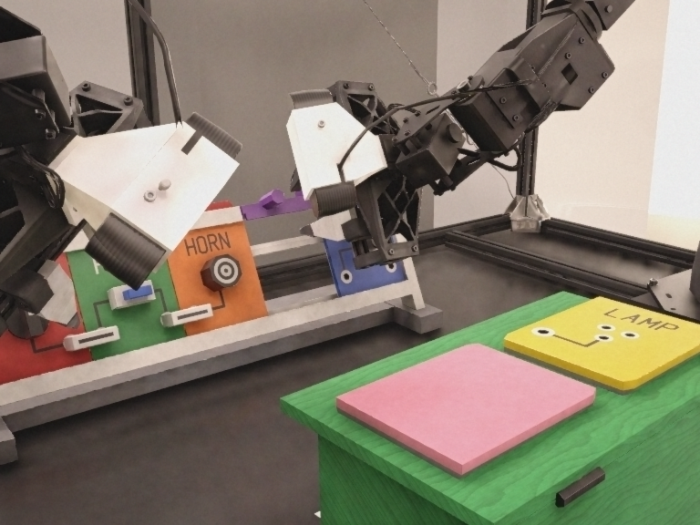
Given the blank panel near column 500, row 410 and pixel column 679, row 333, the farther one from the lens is pixel column 679, row 333.
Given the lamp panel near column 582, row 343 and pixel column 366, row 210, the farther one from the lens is pixel column 366, row 210.
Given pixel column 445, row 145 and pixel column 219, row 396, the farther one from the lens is pixel column 219, row 396.
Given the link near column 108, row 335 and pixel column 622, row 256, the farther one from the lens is pixel column 622, row 256.
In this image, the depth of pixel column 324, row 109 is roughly 0.532 meters.
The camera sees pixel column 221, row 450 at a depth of 0.579 meters.
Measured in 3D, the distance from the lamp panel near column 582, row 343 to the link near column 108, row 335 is 0.359 meters.
